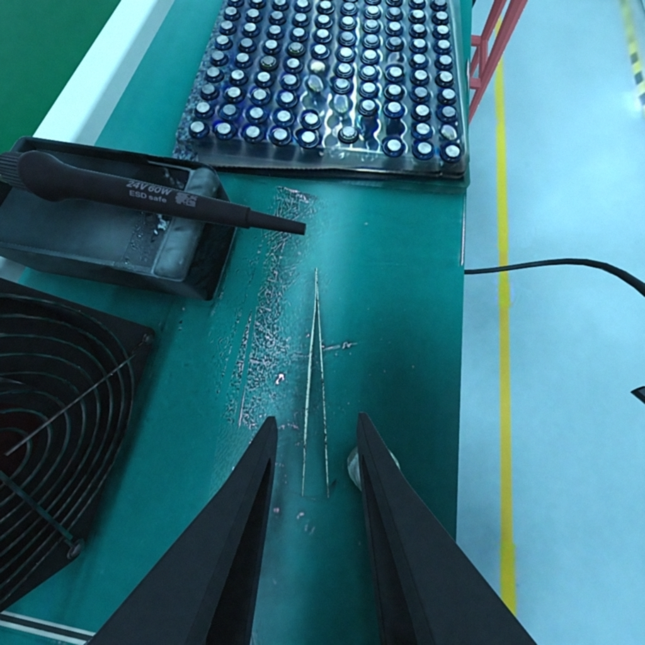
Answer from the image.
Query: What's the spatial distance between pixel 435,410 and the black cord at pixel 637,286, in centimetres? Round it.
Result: Close to 16 cm.
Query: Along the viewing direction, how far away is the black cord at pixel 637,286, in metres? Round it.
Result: Looks like 0.15 m.
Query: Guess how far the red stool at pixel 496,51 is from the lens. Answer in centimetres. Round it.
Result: Roughly 91 cm from the viewpoint.
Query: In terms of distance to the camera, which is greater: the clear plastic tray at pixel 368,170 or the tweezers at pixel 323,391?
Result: The clear plastic tray is the farther one.
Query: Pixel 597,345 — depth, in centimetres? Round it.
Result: Somewhere near 90 cm.
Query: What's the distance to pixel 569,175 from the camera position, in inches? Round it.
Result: It's about 44 in away.
